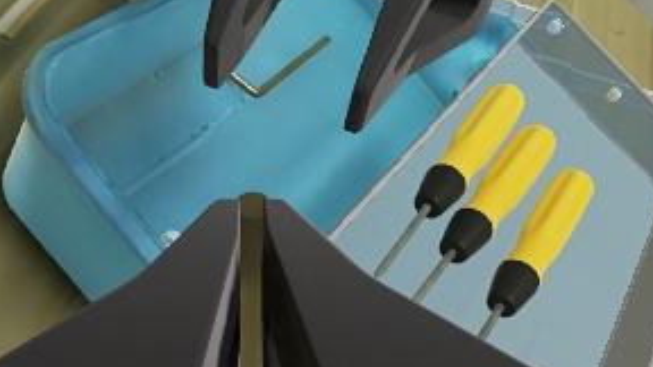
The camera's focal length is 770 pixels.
Query: Tell me how far into the scene the yellow handled screwdriver @ column 533, row 239 sits, measured from the camera. Answer in centimetres. No need to be exact. Say it as you would aloud.
Result: thirty centimetres
Query: i need the depth for the surface at column 441, row 30
Answer in centimetres. No need to be exact. Say it as you would aloud.
Result: nineteen centimetres
Query: How much further away from here is the surface at column 395, row 107 than the surface at column 454, row 354 in centimetres? No need to be exact. Say it as you would aloud.
Result: thirty-eight centimetres
Query: Verify: the surface at column 114, row 146 has smaller depth from the camera than the surface at column 495, row 26. Answer yes or no.
Result: yes
Query: From the camera, how far is the surface at column 180, row 159 in centimetres? No need to be exact. Say it as you would aloud.
Result: thirty-two centimetres
Query: How far does the surface at column 14, row 75 lie from the point of view of this shot in centimetres? No need to be exact. Say it as you would aloud.
Result: twenty-nine centimetres
Query: Work out how far the yellow handled screwdriver @ column 533, row 239 is from the surface at column 454, row 354. Answer in centimetres. No need to be exact. Say it as you would aloud.
Result: twenty-six centimetres
